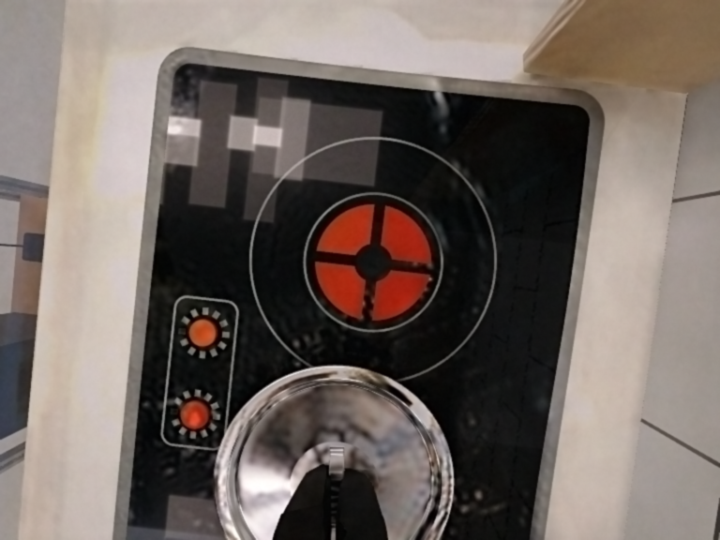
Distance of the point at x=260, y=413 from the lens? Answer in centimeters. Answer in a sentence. It's roughly 13.9 cm from the lens.
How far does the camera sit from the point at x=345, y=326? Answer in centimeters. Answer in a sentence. It's roughly 14.8 cm from the lens.
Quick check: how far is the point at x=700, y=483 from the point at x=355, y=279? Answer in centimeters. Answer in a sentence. It's about 15.0 cm.
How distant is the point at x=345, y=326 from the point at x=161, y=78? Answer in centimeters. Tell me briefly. Close to 13.4 cm.
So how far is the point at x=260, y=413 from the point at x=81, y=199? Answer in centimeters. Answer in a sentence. I'd say 12.5 cm.
